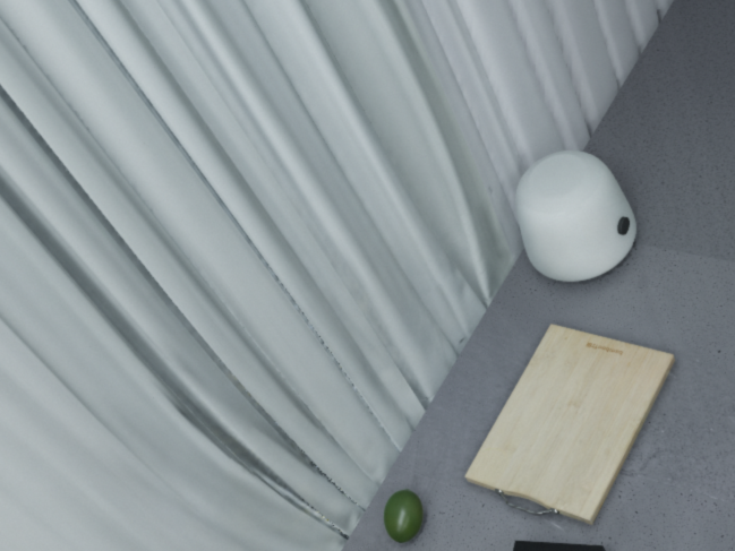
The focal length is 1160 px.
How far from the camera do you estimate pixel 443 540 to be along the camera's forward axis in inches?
72.50

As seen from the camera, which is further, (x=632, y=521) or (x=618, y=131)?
(x=618, y=131)

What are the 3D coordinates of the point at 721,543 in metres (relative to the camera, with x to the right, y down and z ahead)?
(0.515, 0.390, 1.653)

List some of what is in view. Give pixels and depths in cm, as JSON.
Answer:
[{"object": "dark green lime", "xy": [399, 518], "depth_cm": 182.9}, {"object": "white rounded appliance", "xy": [571, 195], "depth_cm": 195.4}, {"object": "wooden cutting board", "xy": [577, 376], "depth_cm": 192.0}]

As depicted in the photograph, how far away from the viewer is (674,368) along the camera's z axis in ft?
6.153

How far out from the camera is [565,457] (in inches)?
71.99

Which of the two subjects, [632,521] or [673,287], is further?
[673,287]

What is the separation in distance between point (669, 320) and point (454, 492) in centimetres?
46.5

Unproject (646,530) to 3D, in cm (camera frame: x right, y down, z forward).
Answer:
(41.8, 38.2, 171.4)

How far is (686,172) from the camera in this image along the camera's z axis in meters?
2.136

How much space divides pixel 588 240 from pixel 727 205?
11.04 inches

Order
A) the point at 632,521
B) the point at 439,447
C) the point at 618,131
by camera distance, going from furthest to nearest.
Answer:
the point at 618,131 → the point at 439,447 → the point at 632,521

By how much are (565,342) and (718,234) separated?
0.336 m

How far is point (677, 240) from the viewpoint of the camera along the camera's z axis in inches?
80.41

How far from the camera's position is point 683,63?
2324 millimetres

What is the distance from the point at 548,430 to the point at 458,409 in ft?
0.610

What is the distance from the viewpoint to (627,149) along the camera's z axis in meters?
2.232

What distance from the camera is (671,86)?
2297 mm
